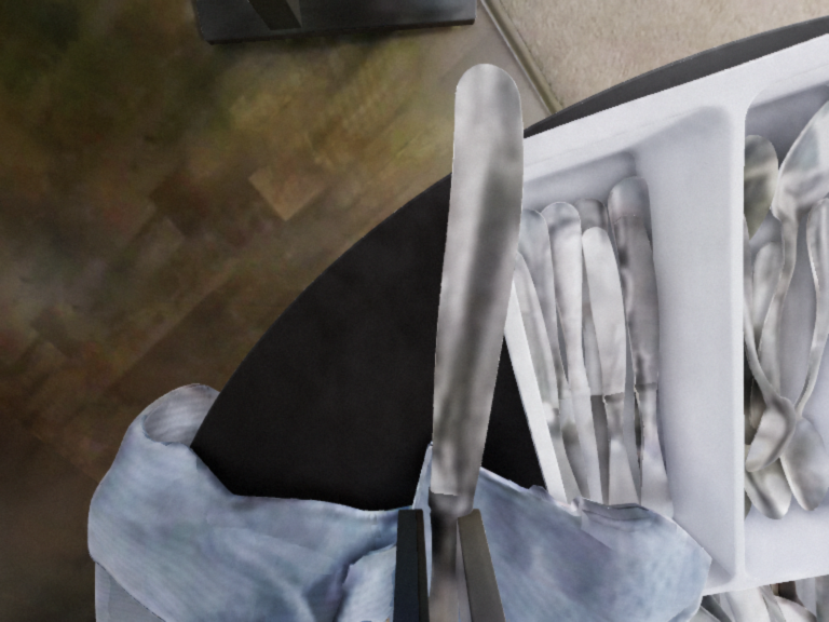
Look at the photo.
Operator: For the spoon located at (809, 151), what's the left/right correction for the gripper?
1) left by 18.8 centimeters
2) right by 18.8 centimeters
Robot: 2
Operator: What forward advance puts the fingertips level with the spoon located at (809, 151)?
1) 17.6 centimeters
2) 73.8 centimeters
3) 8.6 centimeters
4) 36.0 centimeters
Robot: 3
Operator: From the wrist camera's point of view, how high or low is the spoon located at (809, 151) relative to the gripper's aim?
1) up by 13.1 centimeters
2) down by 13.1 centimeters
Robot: 1
